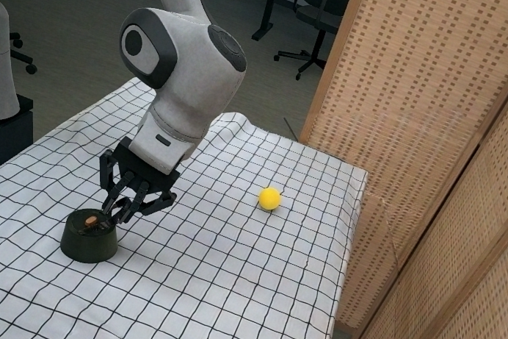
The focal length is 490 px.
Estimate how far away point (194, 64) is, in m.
0.627
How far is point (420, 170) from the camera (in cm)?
146.8
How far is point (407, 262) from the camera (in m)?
1.636
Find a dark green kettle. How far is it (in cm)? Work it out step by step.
Pixel: (108, 244)
Edges: (67, 218), (116, 233)
Apparent size = sqrt((116 - 67)^2 + (233 - 218)^2) = 51 px
True size ≈ 8.4 cm
Distance from the camera = focal length * true size / apparent size = 490 * 8.4 / 51 = 80.7 cm
